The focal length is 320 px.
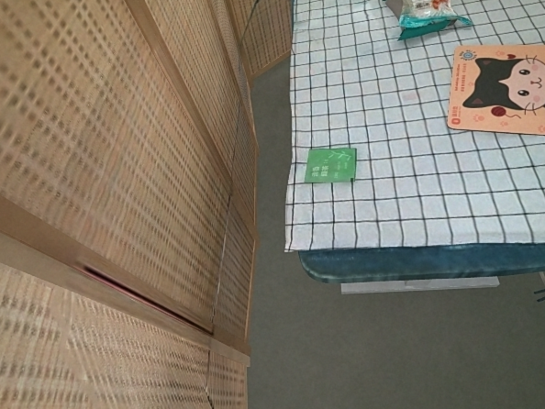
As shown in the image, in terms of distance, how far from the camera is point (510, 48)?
2.424 feet

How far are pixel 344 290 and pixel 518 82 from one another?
0.806 metres

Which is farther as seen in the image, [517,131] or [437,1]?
[437,1]

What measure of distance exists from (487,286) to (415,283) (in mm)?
249

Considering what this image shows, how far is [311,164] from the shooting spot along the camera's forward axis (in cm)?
67.5

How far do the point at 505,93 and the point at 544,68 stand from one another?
0.345 ft

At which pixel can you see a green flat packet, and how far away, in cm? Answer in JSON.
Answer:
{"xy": [341, 167], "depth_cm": 65.4}

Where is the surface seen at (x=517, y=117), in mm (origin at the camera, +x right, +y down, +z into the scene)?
(476, -161, 637)

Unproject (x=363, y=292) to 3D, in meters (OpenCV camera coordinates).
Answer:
(0.363, 0.344, 1.208)

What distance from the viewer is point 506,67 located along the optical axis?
0.711 meters

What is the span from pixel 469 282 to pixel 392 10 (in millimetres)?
911

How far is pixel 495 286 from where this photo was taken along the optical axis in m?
1.131

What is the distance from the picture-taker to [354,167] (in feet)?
2.130

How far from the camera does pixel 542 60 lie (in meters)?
0.701

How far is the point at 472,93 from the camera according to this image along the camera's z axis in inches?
27.18

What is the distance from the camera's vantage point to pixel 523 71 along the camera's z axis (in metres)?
0.697

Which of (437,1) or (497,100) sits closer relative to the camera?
(497,100)

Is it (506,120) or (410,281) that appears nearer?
(506,120)
